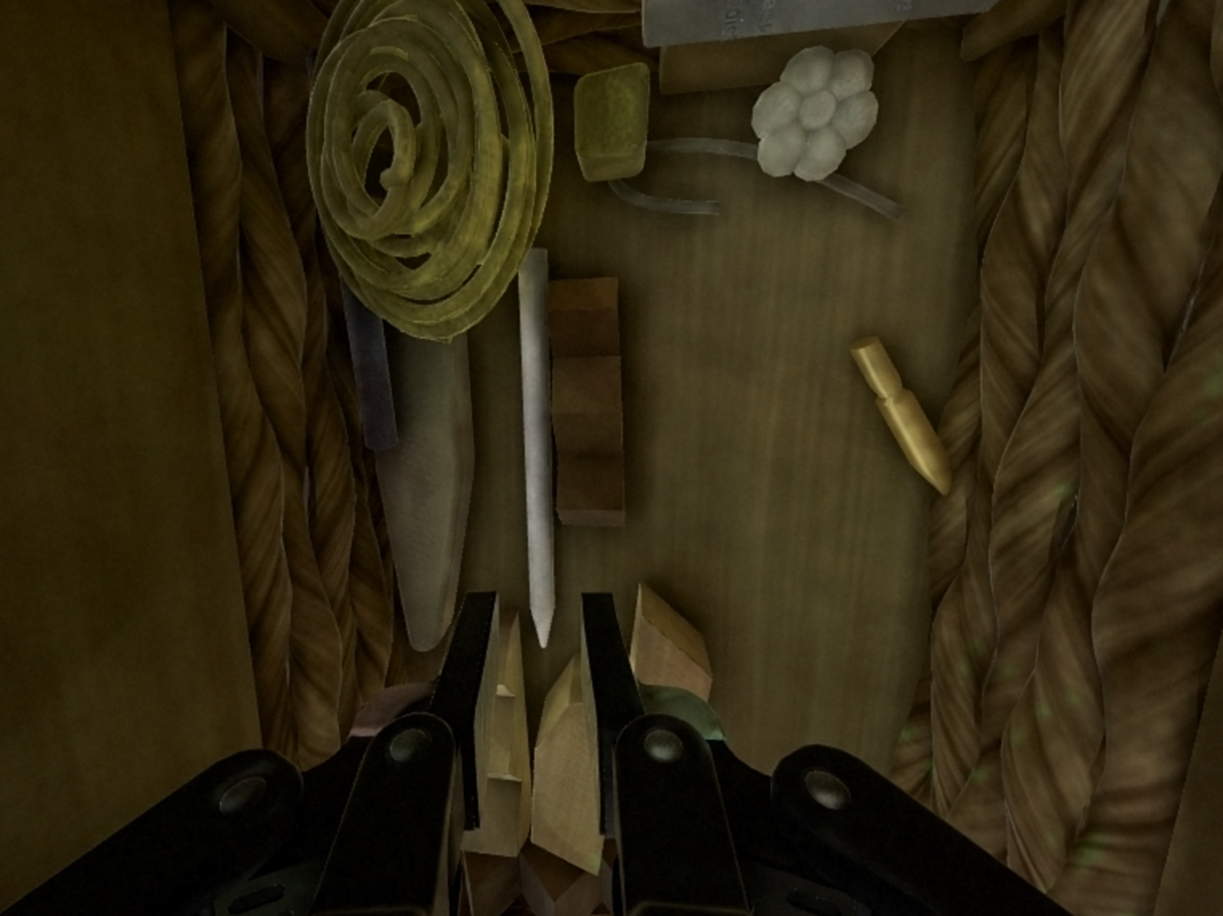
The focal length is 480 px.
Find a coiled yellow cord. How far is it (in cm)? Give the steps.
Location: (475, 207)
Endpoints: (306, 141), (553, 141)
Apparent size = 553 − 306 = 247 px
Real size ≈ 4.8 cm
Depth = focal length × real size ÷ apparent size = 480 × 4.8 ÷ 247 = 9.3 cm
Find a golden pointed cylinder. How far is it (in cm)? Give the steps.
Location: (880, 372)
Endpoints: (860, 338), (948, 492)
Apparent size = √((948 − 860)² + (492 − 338)²) = 177 px
Real size ≈ 4.8 cm
Depth = focal length × real size ÷ apparent size = 480 × 4.8 ÷ 177 = 13.0 cm
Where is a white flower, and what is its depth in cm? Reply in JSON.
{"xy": [841, 109], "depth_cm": 11.1}
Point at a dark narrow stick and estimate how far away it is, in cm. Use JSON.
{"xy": [377, 417], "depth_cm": 13.6}
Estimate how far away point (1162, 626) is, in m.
0.080
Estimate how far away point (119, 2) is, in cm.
7.7
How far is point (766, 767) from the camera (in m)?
0.161
